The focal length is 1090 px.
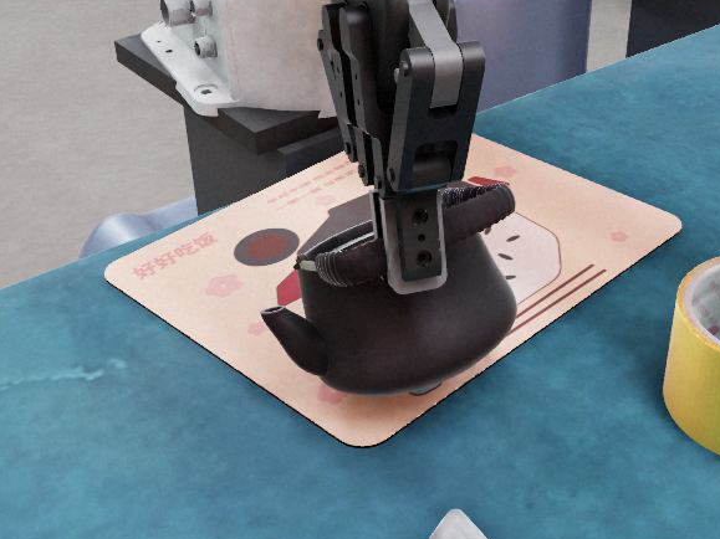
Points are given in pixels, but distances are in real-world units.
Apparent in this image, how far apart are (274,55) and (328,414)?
0.994 ft

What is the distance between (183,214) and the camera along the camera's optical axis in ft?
4.394

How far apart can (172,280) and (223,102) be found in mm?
186

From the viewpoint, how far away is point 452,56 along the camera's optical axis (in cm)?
33.5

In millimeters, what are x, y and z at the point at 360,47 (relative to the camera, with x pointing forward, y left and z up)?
(370, 0, 76)

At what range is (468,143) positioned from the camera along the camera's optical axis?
14.32 inches

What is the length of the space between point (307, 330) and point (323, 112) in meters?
0.288

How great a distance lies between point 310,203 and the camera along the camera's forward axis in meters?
0.646

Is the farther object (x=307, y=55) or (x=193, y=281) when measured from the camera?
(x=307, y=55)

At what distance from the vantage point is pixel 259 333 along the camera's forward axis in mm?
543

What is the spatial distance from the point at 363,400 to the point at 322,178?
210 millimetres

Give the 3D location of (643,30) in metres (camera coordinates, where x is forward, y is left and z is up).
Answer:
(1.074, -0.283, 0.239)

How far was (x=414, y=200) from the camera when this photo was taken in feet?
1.285

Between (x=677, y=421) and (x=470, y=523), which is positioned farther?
(x=677, y=421)

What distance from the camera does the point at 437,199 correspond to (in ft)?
1.319

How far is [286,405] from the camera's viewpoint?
19.66 inches

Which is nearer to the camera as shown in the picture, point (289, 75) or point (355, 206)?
point (355, 206)

